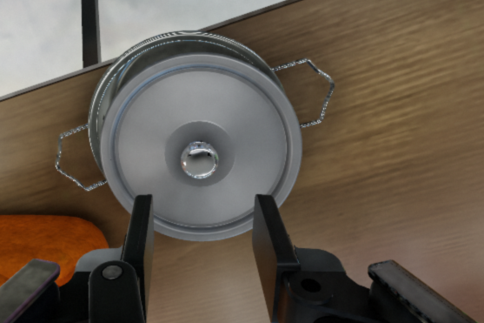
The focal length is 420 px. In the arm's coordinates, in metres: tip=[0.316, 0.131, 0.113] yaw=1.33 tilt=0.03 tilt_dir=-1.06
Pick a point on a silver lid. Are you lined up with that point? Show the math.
Silver lid: at (188, 121)
Where the gripper would land: (200, 162)
Error right in the picture ~ -0.006 m
Error up in the picture ~ 0.015 m
Picture right, in the arm's axes = (cos(yaw), sin(yaw)) = (cos(1.33), sin(1.33)) = (0.238, 0.971)
Picture up, in the arm's axes = (-sin(yaw), cos(yaw)) = (-0.971, 0.238)
Move = error right * picture right + error up * picture up = -0.006 * (0.238, 0.971) + 0.015 * (-0.971, 0.238) = (-0.016, -0.002) m
Target = tip + move = (0.316, 0.131) + (-0.016, -0.002) = (0.300, 0.129) m
Distance to move = sqrt((-0.016)**2 + (-0.002)**2) = 0.016 m
Lined up (within 0.02 m)? 0.016 < 0.02, so yes
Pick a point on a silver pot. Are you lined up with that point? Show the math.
Silver pot: at (124, 70)
Where the gripper would land: (200, 162)
Error right in the picture ~ -0.041 m
Error up in the picture ~ 0.031 m
Picture right, in the arm's axes = (cos(yaw), sin(yaw)) = (cos(1.33), sin(1.33)) = (0.238, 0.971)
Picture up, in the arm's axes = (-sin(yaw), cos(yaw)) = (-0.971, 0.238)
Move = error right * picture right + error up * picture up = -0.041 * (0.238, 0.971) + 0.031 * (-0.971, 0.238) = (-0.040, -0.032) m
Target = tip + move = (0.316, 0.131) + (-0.040, -0.032) = (0.276, 0.099) m
Distance to move = sqrt((-0.040)**2 + (-0.032)**2) = 0.051 m
Lined up (within 0.02 m)? 0.051 >= 0.02, so no
